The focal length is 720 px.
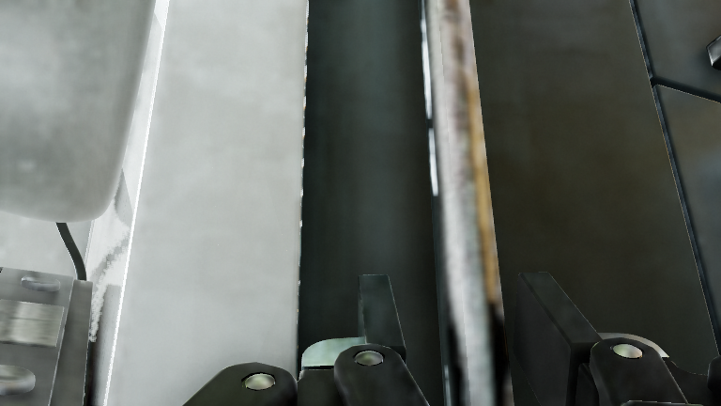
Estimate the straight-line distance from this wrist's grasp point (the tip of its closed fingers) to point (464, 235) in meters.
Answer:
0.019

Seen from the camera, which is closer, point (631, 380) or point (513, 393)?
point (631, 380)

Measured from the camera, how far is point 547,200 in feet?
0.773

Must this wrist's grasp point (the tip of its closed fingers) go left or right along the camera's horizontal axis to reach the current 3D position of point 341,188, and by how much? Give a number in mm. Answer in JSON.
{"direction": "left", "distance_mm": 27}

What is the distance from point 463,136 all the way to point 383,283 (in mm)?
51

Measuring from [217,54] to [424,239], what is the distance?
0.078 m

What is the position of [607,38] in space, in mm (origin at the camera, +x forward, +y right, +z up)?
(290, 100, 66)

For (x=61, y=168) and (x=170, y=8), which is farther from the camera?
(x=61, y=168)

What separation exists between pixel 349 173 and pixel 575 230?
7.9cm

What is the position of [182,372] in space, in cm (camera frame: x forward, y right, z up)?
(14.5, -3.6, -3.4)

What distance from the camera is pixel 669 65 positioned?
11.74 inches

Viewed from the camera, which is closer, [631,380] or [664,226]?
[631,380]

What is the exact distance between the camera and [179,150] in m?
0.168

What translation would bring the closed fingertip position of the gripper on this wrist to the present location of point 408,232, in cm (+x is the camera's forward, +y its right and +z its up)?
(3.9, -0.7, 1.7)

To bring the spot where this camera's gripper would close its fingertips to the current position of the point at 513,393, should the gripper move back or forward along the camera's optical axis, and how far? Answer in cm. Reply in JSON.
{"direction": "forward", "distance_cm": 2.8}

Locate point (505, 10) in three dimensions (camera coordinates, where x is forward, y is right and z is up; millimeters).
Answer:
(272, 55, 73)

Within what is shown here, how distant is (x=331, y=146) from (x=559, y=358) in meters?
0.099

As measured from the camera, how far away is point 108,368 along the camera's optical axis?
0.143m

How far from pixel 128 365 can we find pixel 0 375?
3.8 centimetres

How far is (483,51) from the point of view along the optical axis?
0.256 m

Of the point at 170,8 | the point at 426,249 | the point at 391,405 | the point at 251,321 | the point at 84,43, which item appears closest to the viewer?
the point at 391,405

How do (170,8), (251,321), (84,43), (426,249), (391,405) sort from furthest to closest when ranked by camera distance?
(84,43)
(426,249)
(170,8)
(251,321)
(391,405)

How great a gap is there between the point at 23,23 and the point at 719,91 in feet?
0.884

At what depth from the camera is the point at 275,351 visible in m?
0.155

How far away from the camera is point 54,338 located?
0.636 ft

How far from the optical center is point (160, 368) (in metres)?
0.144

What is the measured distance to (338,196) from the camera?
0.669 feet
